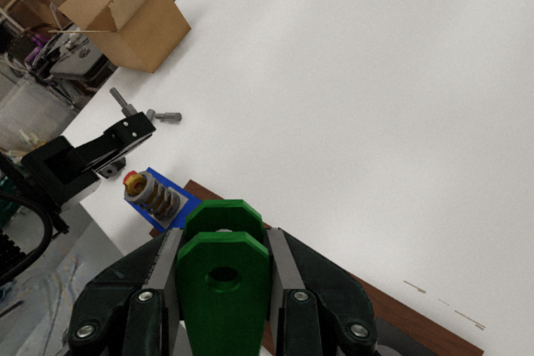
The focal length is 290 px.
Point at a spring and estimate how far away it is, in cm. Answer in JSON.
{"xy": [160, 217], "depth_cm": 26.0}
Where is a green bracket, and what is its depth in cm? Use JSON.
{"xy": [233, 266], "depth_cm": 8.8}
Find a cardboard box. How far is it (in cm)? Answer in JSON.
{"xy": [139, 44], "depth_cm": 56.9}
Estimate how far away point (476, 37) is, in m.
0.278
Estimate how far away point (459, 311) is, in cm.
18.7
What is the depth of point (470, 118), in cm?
24.4
